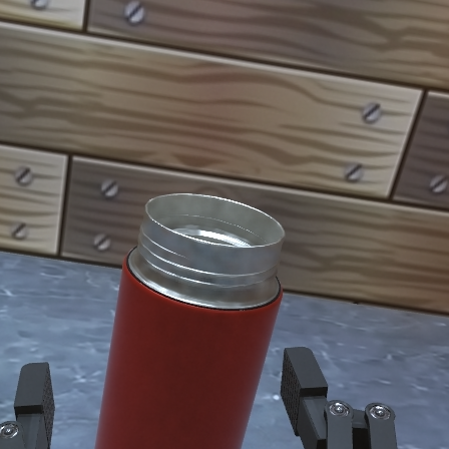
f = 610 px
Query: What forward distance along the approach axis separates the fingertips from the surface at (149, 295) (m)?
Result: 0.048 metres.
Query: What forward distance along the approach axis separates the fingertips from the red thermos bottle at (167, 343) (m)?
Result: 0.040 metres.
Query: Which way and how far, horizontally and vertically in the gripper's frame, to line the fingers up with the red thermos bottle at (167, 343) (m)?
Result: 0.003 metres right, 0.016 metres down.
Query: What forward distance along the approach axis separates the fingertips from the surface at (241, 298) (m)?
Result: 0.045 metres.
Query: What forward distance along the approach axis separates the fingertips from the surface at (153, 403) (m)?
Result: 0.038 metres.
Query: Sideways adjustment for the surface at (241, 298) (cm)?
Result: 3.1 centimetres right.
